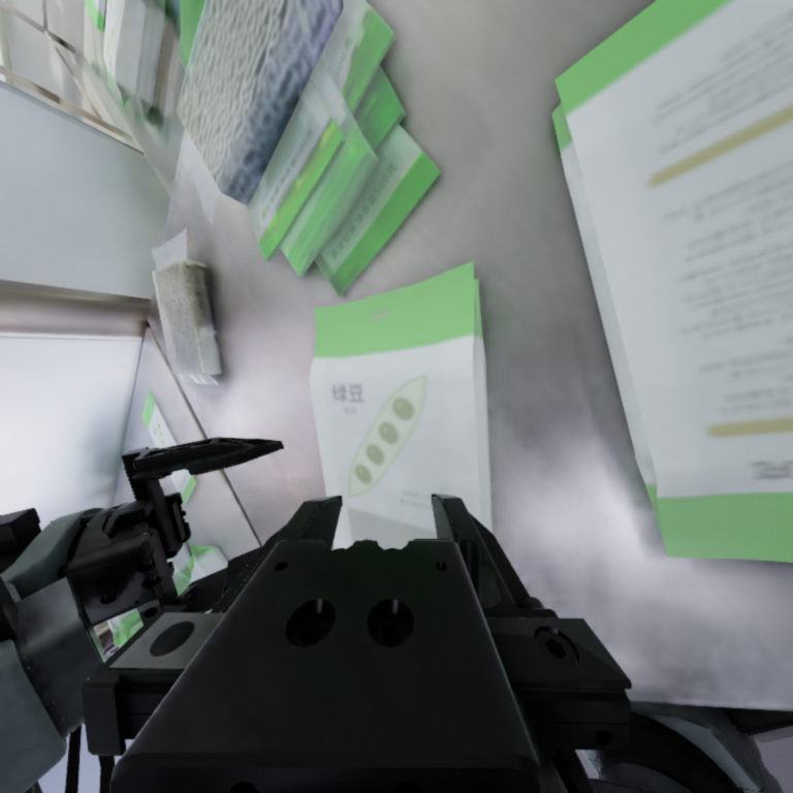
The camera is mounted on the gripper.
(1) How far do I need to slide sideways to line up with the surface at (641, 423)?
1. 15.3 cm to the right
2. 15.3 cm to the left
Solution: 1.
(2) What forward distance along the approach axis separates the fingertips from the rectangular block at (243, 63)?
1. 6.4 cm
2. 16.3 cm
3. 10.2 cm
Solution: 3.
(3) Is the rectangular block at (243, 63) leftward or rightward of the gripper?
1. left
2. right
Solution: 1.
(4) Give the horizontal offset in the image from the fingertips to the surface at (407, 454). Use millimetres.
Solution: 13 mm to the right
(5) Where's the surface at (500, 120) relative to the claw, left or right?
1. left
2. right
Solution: 2.
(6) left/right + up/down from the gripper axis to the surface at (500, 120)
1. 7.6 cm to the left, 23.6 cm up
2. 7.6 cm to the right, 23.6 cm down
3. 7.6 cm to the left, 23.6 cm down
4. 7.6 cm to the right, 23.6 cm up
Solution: 4.
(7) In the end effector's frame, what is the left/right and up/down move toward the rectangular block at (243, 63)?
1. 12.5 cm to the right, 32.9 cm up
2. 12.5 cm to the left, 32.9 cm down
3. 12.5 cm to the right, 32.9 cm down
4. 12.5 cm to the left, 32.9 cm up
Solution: 4.
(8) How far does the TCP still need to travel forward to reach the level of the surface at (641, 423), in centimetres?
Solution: 2.0 cm
